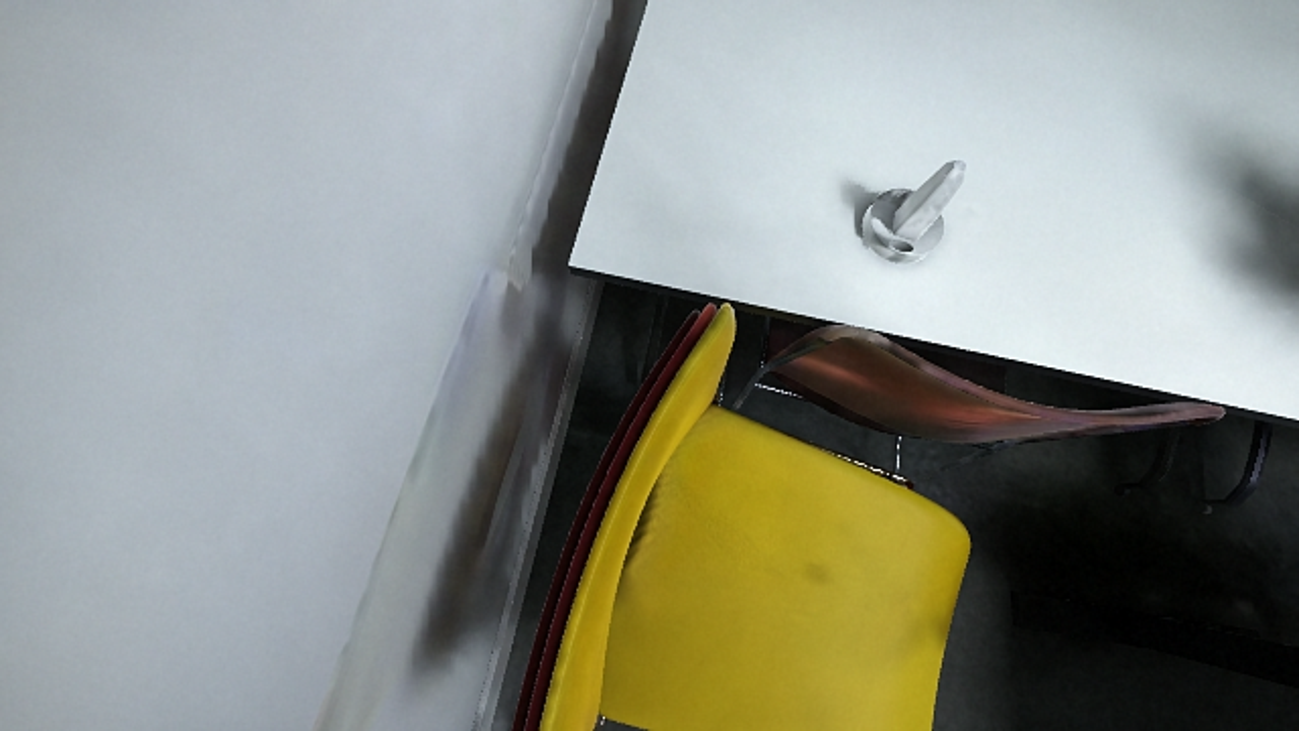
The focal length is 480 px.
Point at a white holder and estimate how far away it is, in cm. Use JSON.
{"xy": [914, 220], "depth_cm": 55.8}
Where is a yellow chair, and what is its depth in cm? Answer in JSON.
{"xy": [754, 630], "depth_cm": 70.3}
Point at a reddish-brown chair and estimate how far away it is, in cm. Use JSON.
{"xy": [865, 362], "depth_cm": 59.4}
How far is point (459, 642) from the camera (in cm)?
73.8
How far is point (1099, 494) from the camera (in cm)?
127.0
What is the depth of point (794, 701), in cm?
66.6
